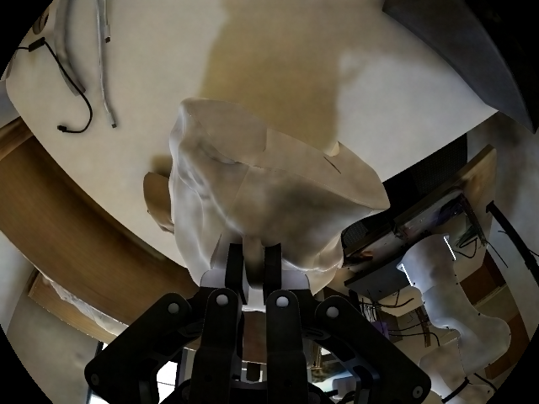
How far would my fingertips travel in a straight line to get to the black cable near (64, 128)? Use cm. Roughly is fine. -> I'd put it at 40 cm.
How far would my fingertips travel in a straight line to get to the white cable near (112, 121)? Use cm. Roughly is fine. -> I'd put it at 29 cm.
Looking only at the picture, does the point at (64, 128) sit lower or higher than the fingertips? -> In the picture, the point at (64, 128) appears higher than the fingertips.
